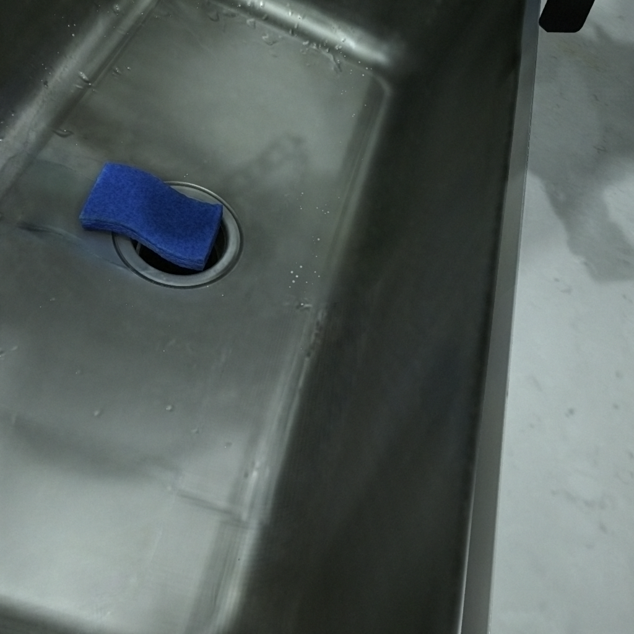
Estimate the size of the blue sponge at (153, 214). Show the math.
Actual span ~ 11.5 cm
Edge pixels: (91, 190), (215, 239)
Apparent span = sqrt((215 - 91)**2 + (239 - 190)**2) = 133 px
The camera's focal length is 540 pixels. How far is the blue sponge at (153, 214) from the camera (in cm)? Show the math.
Depth = focal length * actual span / apparent span = 540 * 11.5 / 133 = 46.7 cm
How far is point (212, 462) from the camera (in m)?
0.42
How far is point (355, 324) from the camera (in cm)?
48.2
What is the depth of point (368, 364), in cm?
42.2
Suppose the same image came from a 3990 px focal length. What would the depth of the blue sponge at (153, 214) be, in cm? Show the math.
Depth = focal length * actual span / apparent span = 3990 * 11.5 / 133 = 345.0 cm
